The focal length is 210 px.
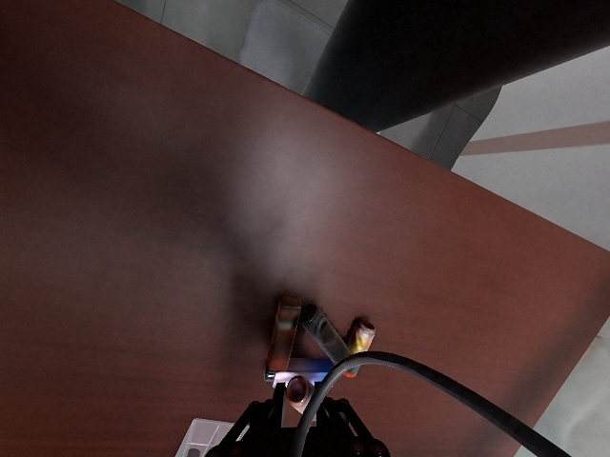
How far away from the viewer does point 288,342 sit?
200 millimetres

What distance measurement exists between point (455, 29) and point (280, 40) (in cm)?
63.7

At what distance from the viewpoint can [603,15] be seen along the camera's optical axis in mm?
76

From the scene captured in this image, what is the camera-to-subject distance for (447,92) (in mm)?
144

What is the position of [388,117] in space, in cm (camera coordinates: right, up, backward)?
(8.3, 11.0, -20.6)

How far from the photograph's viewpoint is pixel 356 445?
0.104 metres

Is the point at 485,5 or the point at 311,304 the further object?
the point at 311,304

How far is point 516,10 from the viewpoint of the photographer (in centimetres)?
8.5

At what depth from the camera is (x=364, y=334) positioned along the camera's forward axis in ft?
0.716

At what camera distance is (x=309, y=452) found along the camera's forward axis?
0.101 metres

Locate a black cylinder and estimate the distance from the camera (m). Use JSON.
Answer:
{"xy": [332, 353], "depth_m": 0.213}

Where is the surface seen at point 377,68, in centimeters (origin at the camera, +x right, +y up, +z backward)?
(5.5, 12.1, -15.6)

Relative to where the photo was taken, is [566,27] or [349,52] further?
[349,52]

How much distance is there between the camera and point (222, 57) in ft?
0.500

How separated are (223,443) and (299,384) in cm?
6.5

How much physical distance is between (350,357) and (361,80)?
207 mm

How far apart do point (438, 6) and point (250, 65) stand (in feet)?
2.009

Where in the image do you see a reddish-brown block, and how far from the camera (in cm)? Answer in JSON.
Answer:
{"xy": [277, 362], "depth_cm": 20.4}

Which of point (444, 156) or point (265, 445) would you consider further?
point (444, 156)
